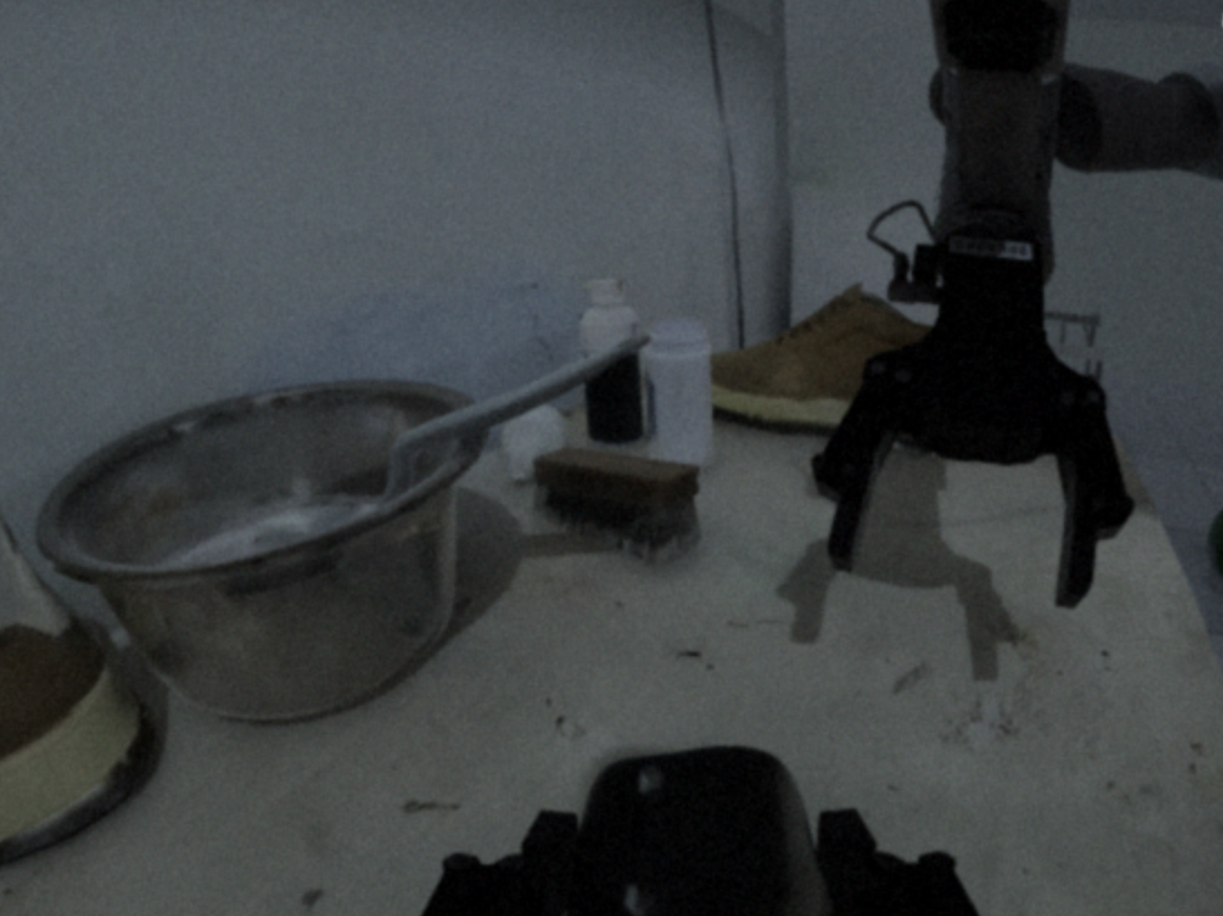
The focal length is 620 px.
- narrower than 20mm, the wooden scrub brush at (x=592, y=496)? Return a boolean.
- false
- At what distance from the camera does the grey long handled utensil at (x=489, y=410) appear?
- It's about 235mm away.
